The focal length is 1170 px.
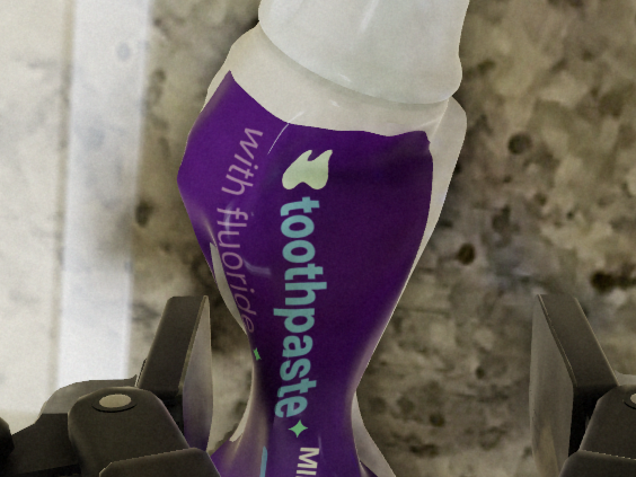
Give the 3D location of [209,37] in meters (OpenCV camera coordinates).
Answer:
(-0.017, -0.032, 0.188)

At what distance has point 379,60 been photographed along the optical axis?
15.9 cm

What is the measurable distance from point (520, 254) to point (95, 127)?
7.4 cm

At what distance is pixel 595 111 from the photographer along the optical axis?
0.19 m

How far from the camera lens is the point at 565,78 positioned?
19.0 cm

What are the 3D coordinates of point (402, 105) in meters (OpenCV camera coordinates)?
(0.012, -0.018, 0.163)

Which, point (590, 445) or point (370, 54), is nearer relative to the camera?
point (590, 445)

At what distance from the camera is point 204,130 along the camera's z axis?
0.559 feet

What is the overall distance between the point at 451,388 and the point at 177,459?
0.298 ft

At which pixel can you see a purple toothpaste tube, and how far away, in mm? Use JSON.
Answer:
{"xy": [290, 132], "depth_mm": 164}

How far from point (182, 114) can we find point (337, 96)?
40 millimetres

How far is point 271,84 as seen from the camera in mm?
164

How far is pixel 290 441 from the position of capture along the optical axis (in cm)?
18.0

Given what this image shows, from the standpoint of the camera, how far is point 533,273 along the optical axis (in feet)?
0.66

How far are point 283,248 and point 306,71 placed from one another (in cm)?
2.8

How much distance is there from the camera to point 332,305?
177 millimetres
